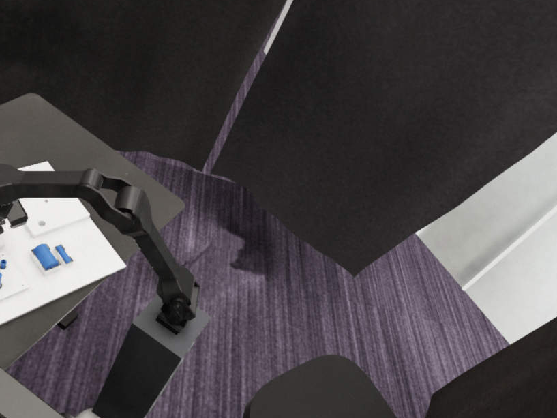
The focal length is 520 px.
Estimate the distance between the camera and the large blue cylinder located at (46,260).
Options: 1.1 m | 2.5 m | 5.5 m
1.1 m

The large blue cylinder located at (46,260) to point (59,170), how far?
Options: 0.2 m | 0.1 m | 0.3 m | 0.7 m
0.3 m

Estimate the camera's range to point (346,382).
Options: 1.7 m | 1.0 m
1.7 m

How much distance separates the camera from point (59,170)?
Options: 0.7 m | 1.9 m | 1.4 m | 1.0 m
1.4 m

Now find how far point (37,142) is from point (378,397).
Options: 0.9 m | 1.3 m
1.3 m

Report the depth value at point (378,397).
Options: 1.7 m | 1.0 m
1.7 m

